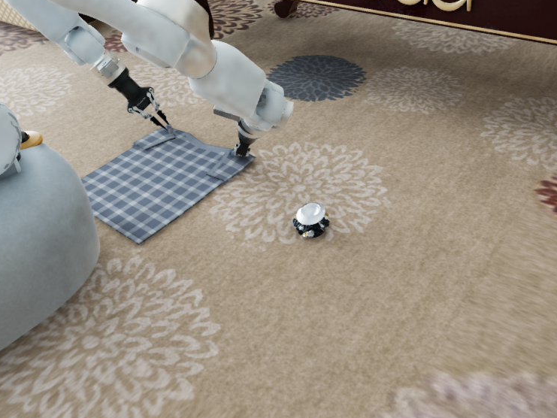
What depth does the camera see the small crumpled container located at [311, 222] at (centimetres)?
=> 119.3 cm
What depth does the camera see the spot at [62, 280] at (centimetres)?
=> 100.3 cm
What depth does the camera see the spot at [537, 201] at (centimetres)?
=> 127.8 cm
What depth does the camera see the spot at [16, 20] at (centimetres)?
=> 220.6 cm
What depth does the camera see the spot at [347, 373] at (centimetres)?
=> 94.7 cm
What depth does the camera see the spot at [500, 276] at (centimetres)?
=> 110.2 cm
